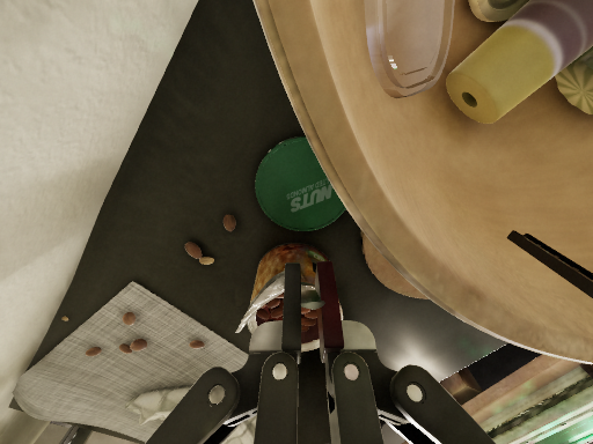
- What's the camera's distance to the yellow purple cylinder at x=504, y=69?
(1) 0.121 m
(2) 0.200 m
(3) 0.331 m
(4) 0.073 m
- 1
- Which way must you shift to be aligned with the gray placemat at x=88, y=385: left or right?
(1) left
(2) right
- 1
- Figure out the distance from the fingertips to pixel x=227, y=36.
(1) 0.079 m
(2) 0.174 m
- 2
- Is the gray placemat at x=88, y=385 still farther away than 0.02 m along the line the tool tip is pointing?
(1) No
(2) Yes
- 1
- Should the end effector go left or right so it's aligned with pixel x=22, y=234?
(1) right
(2) left
- 2
